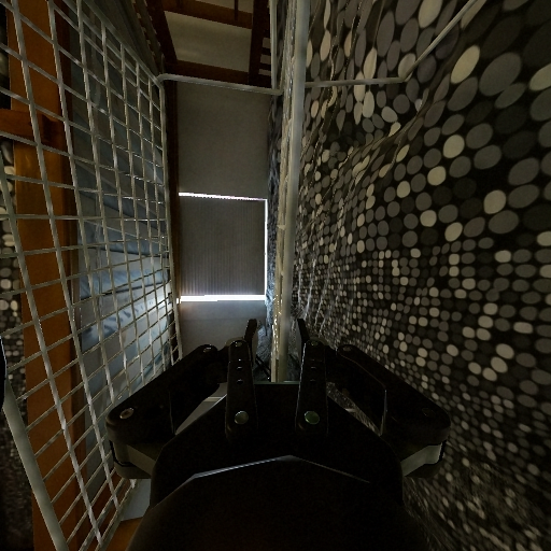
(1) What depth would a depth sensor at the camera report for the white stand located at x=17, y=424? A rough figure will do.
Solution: roughly 15 cm
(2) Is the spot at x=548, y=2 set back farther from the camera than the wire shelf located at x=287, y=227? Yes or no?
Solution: yes
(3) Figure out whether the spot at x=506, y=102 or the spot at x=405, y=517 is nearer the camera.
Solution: the spot at x=405, y=517
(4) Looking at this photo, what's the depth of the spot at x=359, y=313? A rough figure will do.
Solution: roughly 41 cm
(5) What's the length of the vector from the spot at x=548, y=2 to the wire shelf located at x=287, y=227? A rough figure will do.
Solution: roughly 30 cm
